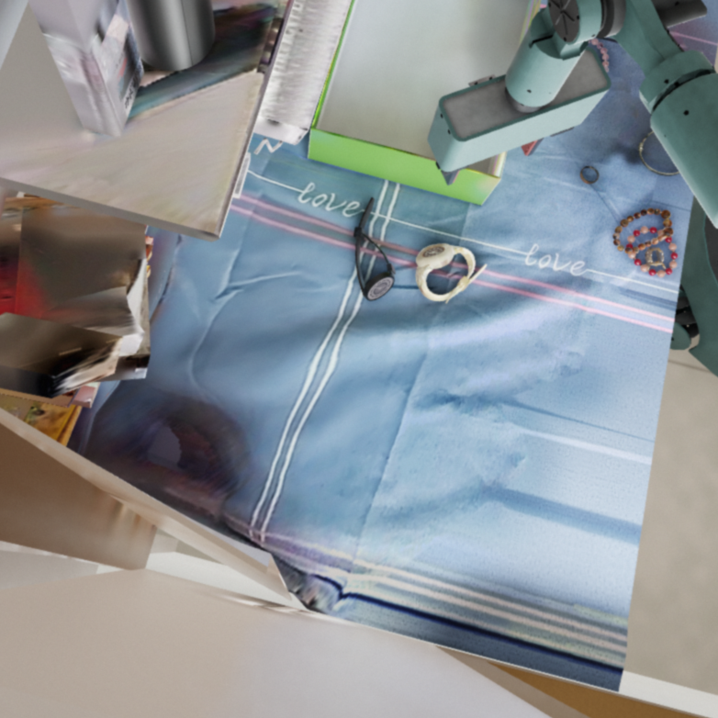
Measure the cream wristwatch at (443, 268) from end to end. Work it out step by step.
True size ≈ 6.6 cm
Endpoints: (421, 292), (463, 247)
Size in pixels = sqrt((463 - 421)^2 + (292 - 247)^2) = 62 px
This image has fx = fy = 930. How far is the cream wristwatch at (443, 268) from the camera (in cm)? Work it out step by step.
Depth = focal length * true size / size in pixels = 930 * 6.6 / 62 = 99.0 cm
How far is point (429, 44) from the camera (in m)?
1.096
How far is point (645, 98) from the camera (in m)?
0.647
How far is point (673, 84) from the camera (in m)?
0.657
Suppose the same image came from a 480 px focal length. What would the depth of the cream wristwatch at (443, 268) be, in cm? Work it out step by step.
Depth = focal length * true size / size in pixels = 480 * 6.6 / 62 = 51.1 cm
